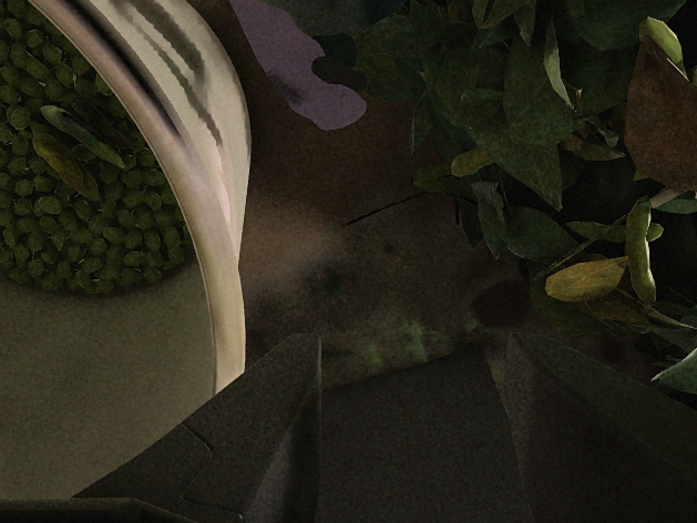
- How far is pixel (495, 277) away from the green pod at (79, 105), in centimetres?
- 26.4 centimetres
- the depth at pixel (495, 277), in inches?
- 19.3 inches
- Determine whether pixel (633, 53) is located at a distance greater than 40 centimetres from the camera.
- no
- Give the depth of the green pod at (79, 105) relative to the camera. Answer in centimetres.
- 42.1 centimetres
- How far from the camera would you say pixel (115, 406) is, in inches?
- 14.2 inches
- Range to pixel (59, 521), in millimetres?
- 36 millimetres
